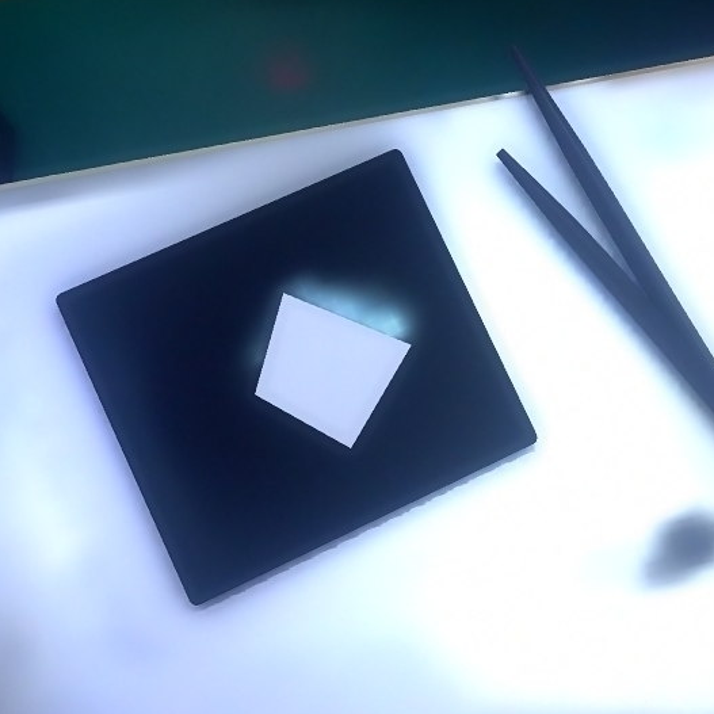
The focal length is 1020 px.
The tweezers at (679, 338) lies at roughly 281 millimeters from the camera.
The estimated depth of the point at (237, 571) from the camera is 268 millimeters.
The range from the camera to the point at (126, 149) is 732 millimeters.
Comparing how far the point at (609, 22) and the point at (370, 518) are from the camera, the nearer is the point at (370, 518).
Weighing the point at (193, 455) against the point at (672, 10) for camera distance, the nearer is the point at (193, 455).
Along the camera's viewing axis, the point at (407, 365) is 278 millimeters out.
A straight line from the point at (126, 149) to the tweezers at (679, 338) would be 537 millimeters long.
